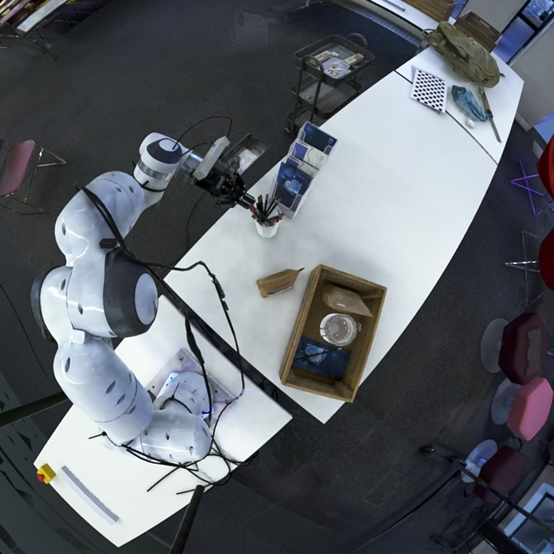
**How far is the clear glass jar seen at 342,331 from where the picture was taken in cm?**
75.7

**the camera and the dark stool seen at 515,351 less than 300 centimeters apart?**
Yes.

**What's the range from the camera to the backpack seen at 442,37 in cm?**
95.0

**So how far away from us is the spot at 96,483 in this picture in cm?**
71.8

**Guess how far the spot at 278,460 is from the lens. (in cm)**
147.2

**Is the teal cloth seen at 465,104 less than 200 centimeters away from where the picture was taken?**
Yes.

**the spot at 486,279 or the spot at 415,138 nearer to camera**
spot at 415,138

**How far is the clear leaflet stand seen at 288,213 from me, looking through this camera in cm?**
88.2

